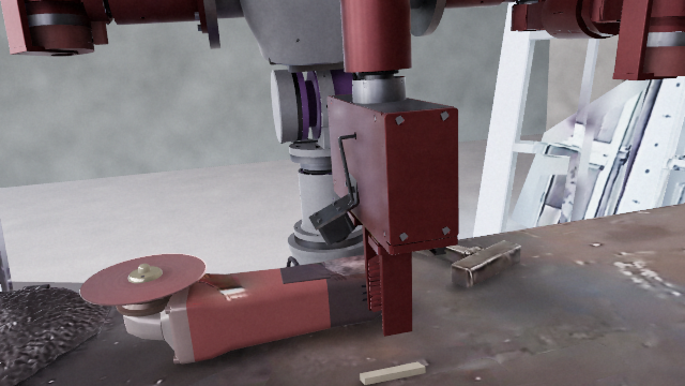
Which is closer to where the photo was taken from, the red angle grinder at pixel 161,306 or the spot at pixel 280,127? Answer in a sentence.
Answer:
That's the red angle grinder at pixel 161,306.
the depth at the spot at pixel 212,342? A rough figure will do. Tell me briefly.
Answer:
Somewhere near 18 inches.
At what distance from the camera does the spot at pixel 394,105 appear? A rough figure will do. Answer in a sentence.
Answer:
The camera is 13 inches from the spot at pixel 394,105.
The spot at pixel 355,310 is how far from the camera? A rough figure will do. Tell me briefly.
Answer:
Estimated at 19 inches.
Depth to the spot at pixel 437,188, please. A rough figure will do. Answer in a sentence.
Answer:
Its depth is about 12 inches.
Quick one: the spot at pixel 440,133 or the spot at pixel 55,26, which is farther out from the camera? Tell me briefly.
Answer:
Looks like the spot at pixel 55,26.
